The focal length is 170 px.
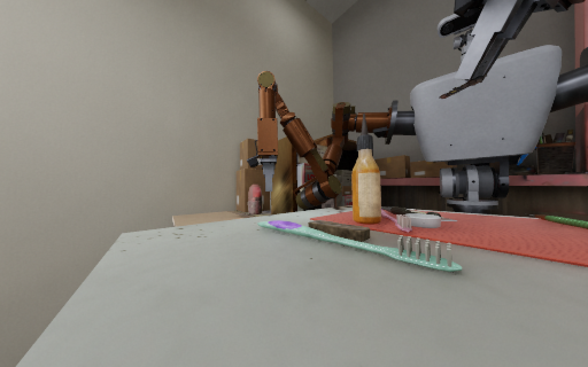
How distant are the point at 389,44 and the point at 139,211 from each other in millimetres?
1852

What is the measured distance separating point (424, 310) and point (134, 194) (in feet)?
3.388

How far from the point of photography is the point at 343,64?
1.538m

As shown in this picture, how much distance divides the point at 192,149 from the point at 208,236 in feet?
2.959

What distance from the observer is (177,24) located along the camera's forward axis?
0.886 m

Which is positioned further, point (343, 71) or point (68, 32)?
point (343, 71)

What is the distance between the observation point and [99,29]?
28.29 inches

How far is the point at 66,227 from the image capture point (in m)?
0.649

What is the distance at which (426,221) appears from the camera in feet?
0.574

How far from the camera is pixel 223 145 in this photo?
100.4 centimetres

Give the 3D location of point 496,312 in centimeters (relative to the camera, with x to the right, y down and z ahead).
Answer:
(7.1, 4.5, 6.0)

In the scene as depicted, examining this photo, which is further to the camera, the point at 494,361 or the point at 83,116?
the point at 83,116

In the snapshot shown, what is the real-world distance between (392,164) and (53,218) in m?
1.617

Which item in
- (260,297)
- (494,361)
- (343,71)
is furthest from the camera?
(343,71)

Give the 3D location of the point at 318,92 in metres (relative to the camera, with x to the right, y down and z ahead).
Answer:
(0.215, -0.794, 1.502)

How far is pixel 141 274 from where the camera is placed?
0.091 meters

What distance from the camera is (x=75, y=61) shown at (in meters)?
0.676
